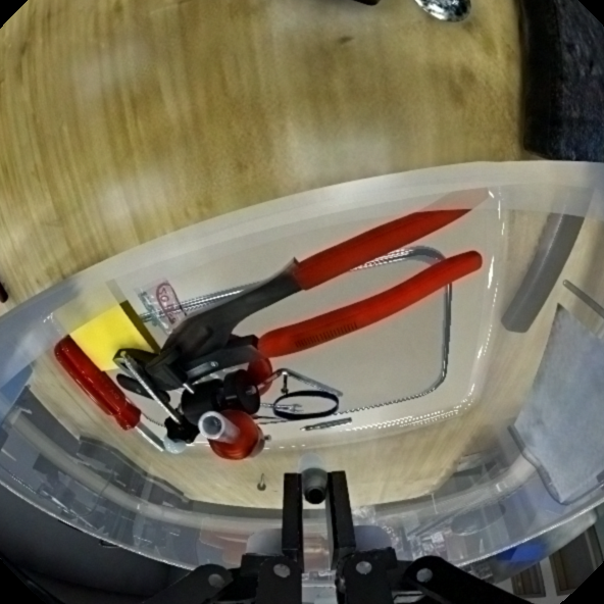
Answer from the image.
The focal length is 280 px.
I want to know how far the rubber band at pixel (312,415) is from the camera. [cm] roughly 20.6 centimetres
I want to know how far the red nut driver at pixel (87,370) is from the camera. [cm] roughly 17.2 centimetres
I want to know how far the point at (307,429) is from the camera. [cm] roughly 21.7 centimetres
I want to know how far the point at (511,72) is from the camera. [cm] roughly 7.4 centimetres
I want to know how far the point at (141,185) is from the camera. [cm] roughly 11.6 centimetres
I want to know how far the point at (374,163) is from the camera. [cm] roughly 11.1 centimetres
